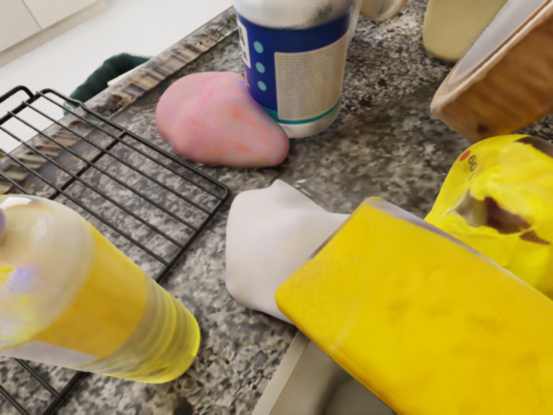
Comparing the yellow dish soap bottle @ 79,275 and the surface at 302,97, the more distant object is the surface at 302,97.
From where the picture was taken, the black wire rack @ 168,155 is about 14 in away.
The estimated depth of the surface at 535,310 from the camera is 5 in.
The distance between the lens and the surface at 484,167 is 8 in.
The surface at 535,310 and the black wire rack @ 168,155 are 13 in apart.
The surface at 287,192 appears at a camera distance of 11 in.
Of the surface at 440,212 and the surface at 36,280, the camera is closer to the surface at 36,280.
The surface at 47,313 has a depth from the camera of 4 in.
